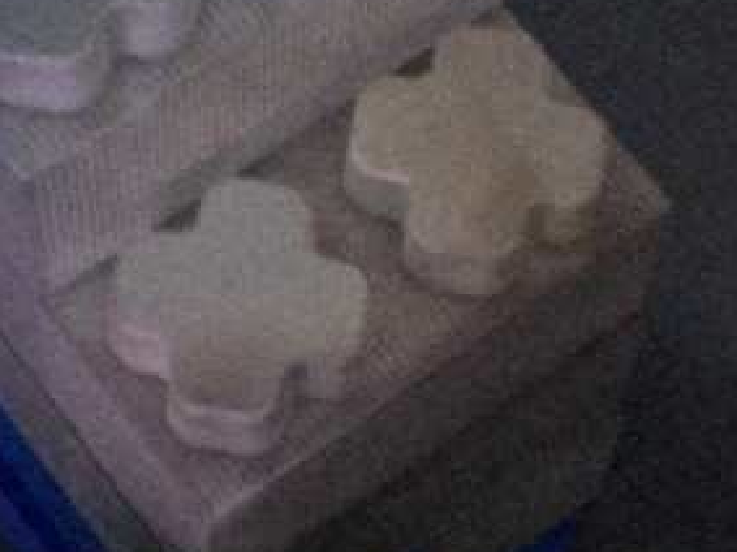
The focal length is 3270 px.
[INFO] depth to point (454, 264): 1.68 metres
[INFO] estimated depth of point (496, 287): 1.70 metres
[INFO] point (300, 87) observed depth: 1.69 metres
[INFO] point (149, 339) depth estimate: 1.65 metres
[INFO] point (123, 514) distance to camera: 1.84 metres
